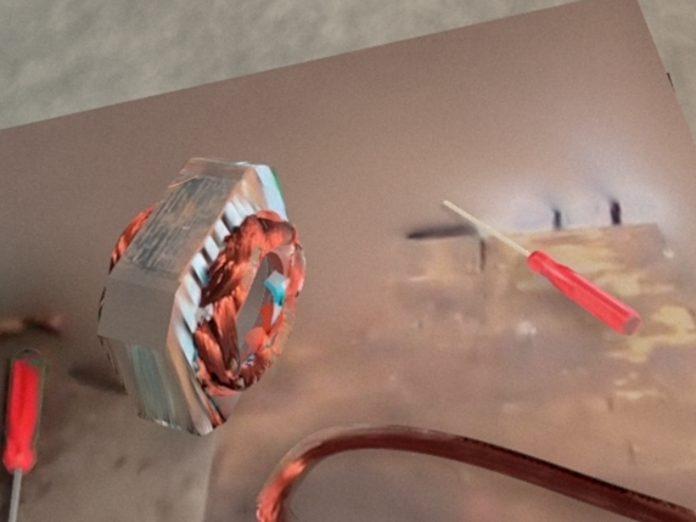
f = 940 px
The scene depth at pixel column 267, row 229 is 50 cm.
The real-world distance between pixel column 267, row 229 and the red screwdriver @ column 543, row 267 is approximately 17 cm.
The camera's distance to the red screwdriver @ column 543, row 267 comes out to 56 cm.
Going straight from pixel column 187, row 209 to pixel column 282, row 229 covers 5 cm.
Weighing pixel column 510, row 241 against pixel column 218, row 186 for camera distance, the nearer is pixel column 218, row 186.
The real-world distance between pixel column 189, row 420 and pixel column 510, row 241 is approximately 23 cm.
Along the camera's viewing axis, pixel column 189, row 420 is 49 cm out.
